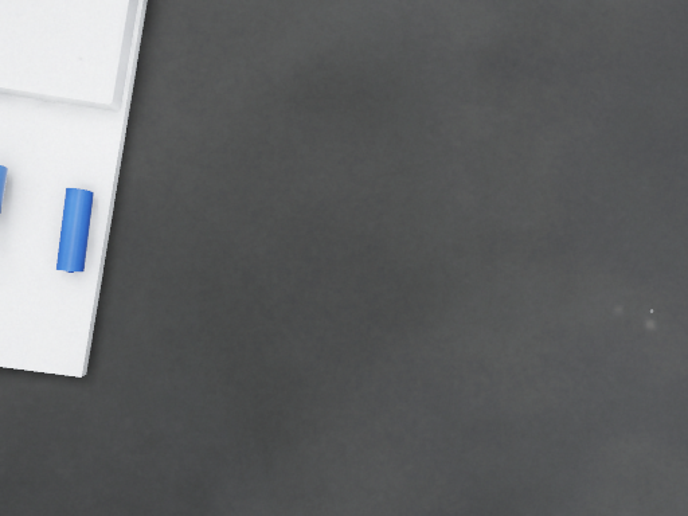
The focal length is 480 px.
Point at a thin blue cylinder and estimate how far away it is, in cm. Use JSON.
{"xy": [74, 203], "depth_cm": 28.5}
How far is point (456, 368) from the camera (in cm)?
31.5
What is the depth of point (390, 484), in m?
0.311
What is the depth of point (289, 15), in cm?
31.7
